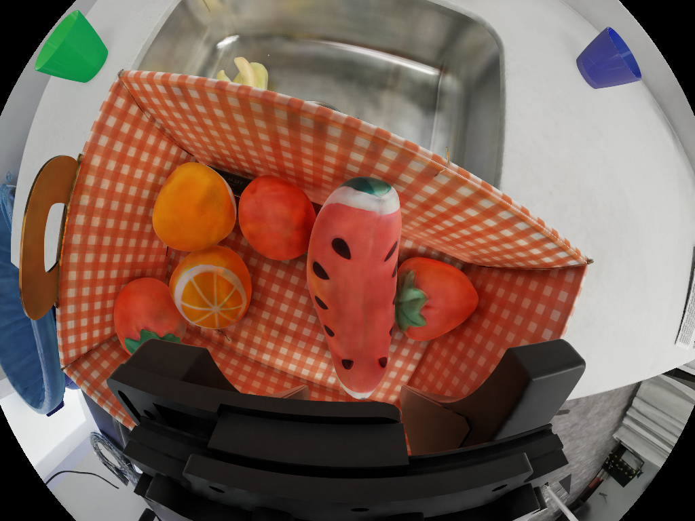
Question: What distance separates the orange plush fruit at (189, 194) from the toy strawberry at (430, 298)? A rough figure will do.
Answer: 14 centimeters

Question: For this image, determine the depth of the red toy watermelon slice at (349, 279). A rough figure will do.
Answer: 12 centimeters

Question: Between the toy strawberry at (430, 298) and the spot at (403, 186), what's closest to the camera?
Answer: the spot at (403, 186)

